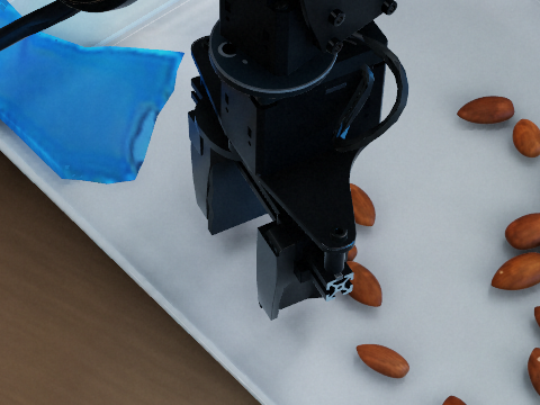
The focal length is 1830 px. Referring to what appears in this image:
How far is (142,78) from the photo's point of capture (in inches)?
28.17

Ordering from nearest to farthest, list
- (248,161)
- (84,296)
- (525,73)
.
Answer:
(248,161), (84,296), (525,73)

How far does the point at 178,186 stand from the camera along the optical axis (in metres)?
0.682

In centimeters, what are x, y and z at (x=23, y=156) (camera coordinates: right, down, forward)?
(-9.3, -1.7, 68.9)

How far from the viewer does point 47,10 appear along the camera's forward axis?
0.506 metres

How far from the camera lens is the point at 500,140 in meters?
0.699

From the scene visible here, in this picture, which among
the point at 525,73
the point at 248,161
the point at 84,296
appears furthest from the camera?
the point at 525,73

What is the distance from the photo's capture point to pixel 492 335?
2.107 feet

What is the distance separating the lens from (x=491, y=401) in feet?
2.051

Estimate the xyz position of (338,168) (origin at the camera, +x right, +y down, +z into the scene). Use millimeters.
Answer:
(22, -11, 592)

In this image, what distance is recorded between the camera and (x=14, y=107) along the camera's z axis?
0.699 metres

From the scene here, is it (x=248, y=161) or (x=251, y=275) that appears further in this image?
(x=251, y=275)

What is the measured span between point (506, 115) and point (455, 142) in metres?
0.023

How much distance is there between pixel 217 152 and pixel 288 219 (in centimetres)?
3.6

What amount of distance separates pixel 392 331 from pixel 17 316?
0.132 metres

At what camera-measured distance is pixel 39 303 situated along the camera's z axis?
65.1 cm

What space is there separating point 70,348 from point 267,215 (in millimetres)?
90

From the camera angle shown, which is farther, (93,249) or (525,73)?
(525,73)

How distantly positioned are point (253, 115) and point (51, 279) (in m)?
0.126

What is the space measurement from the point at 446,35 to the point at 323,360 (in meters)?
0.165

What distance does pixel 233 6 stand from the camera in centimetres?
54.8

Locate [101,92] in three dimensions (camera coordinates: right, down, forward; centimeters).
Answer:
(-6.5, -4.3, 71.1)
